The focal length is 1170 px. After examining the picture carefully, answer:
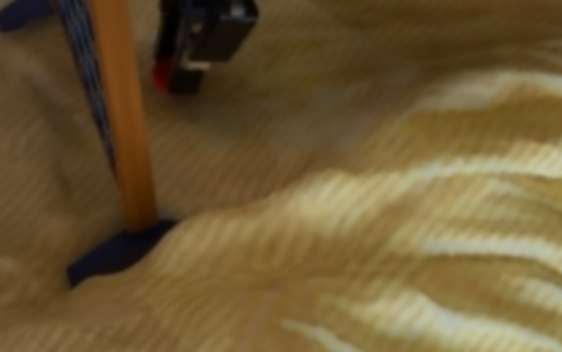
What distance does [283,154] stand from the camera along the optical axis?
2.453ft

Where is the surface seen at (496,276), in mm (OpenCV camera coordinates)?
(124, 57, 682)

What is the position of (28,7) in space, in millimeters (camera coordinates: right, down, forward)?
(-187, -125, 859)

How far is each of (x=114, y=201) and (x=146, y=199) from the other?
58 millimetres

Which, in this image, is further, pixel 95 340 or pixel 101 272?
pixel 101 272

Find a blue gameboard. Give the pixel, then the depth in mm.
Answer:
(105, 20), 576 mm

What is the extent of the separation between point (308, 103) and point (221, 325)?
0.781 feet

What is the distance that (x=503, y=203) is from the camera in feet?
2.314

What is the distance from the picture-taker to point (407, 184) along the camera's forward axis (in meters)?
0.684

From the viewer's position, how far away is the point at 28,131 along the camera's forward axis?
2.525 ft

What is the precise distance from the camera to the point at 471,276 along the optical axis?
675 millimetres

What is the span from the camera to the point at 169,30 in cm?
79.8

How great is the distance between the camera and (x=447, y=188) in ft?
2.269

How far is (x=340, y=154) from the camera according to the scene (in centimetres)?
70.3

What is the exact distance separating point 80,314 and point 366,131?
0.211 metres

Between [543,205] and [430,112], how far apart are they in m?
0.089
